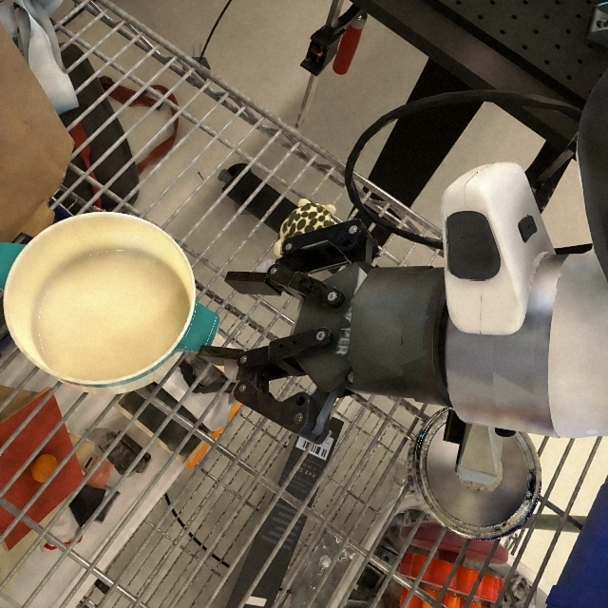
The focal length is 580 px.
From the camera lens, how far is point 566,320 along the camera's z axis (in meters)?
0.244

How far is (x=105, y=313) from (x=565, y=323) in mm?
334

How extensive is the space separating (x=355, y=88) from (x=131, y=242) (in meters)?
1.134

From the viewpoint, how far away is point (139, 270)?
0.466 meters

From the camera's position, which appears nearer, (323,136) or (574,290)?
(574,290)

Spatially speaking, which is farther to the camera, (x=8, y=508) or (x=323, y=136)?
(x=323, y=136)

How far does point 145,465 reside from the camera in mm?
784

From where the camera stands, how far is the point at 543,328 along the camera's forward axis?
0.247m

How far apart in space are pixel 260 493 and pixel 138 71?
98.6cm

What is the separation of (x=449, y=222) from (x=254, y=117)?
0.341 metres

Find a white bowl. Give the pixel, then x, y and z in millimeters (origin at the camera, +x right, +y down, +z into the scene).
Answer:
(113, 328), at (-147, 19, 447)

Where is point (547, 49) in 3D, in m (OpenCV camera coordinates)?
(0.234, -0.244, 0.558)

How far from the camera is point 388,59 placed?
149.3 centimetres

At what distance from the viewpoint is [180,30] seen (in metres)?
1.414

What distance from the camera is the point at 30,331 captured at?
43.0 cm

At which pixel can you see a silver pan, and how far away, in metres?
(411, 470), 0.425 metres

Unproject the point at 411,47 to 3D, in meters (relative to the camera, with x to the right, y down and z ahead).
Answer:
(0.281, -0.668, 1.518)

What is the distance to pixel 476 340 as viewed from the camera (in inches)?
10.32

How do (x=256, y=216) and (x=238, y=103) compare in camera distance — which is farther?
(x=256, y=216)
